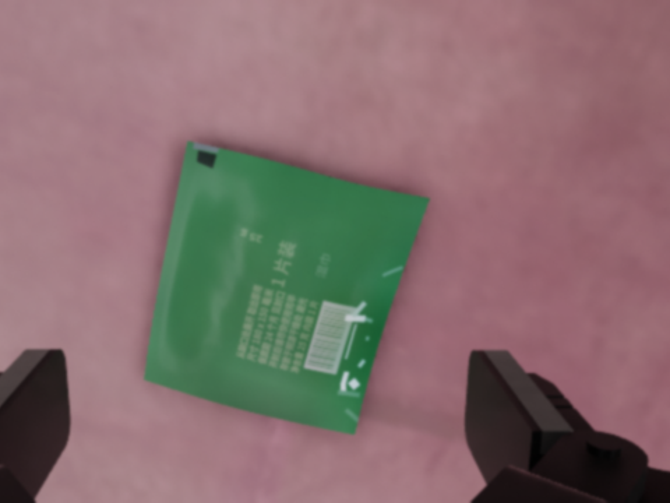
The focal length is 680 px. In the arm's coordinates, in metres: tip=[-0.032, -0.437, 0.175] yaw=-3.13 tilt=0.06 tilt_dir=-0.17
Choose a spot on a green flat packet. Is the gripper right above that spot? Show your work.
Green flat packet: pixel (278, 306)
Where the gripper would land: (291, 271)
Gap right in the image ≈ -0.005 m
Gap up in the image ≈ -0.013 m
Image right, in the arm's axes = (cos(yaw), sin(yaw)) = (cos(-3.13), sin(-3.13)) = (-1.000, -0.012)
Image up, in the arm's axes = (-sin(yaw), cos(yaw)) = (0.012, -1.000)
Move = gap right × image right + gap up × image up = -0.005 × (-1.000, -0.012) + (-0.013) × (0.012, -1.000) = (0.005, 0.013) m
Target = tip + move = (-0.032, -0.437) + (0.005, 0.013) = (-0.027, -0.424) m
Length of the move = √(0.005² + 0.013²) = 0.014 m
Lined up (within 0.02 m)? 0.014 < 0.02, so yes
